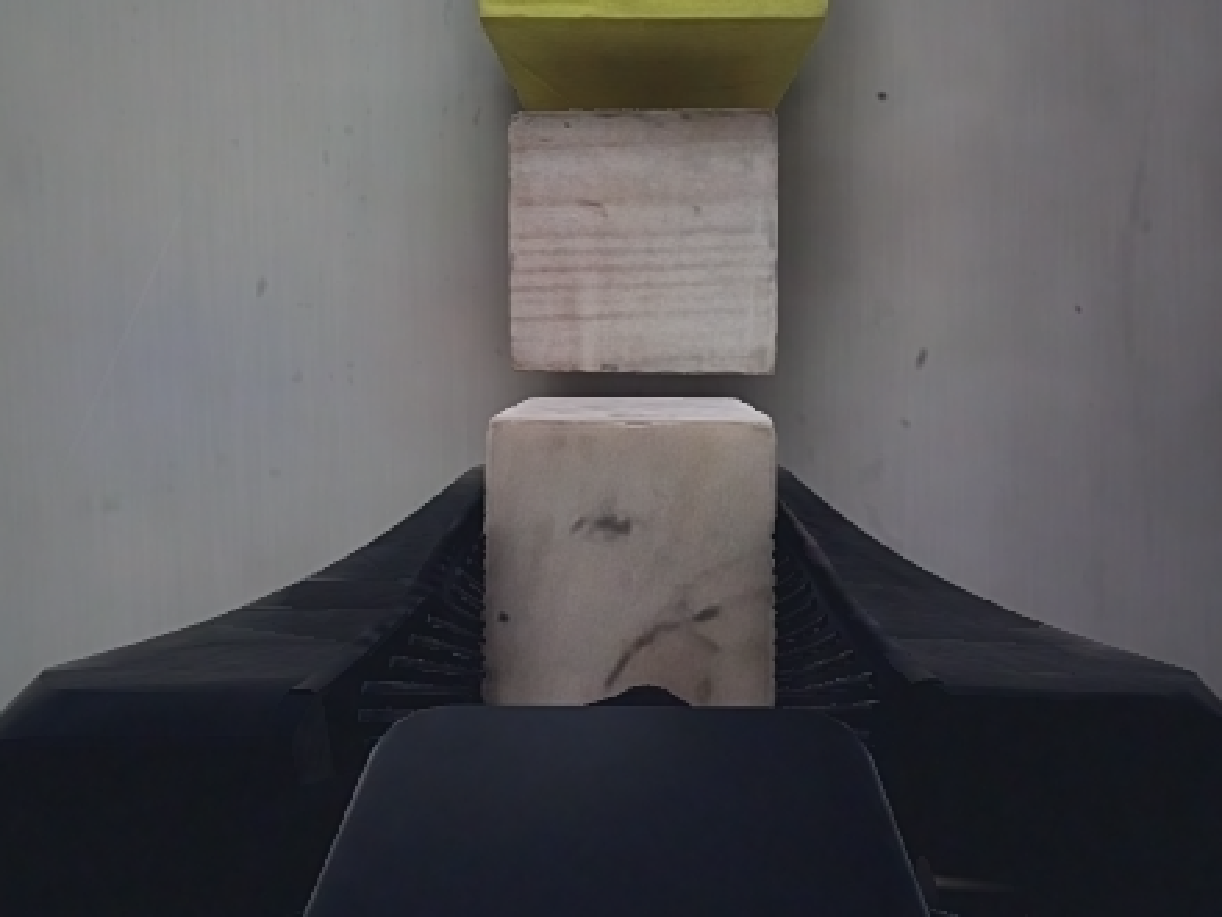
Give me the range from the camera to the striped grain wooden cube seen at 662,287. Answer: 13.4 centimeters.
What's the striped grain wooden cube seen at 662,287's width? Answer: 5.0 centimeters.
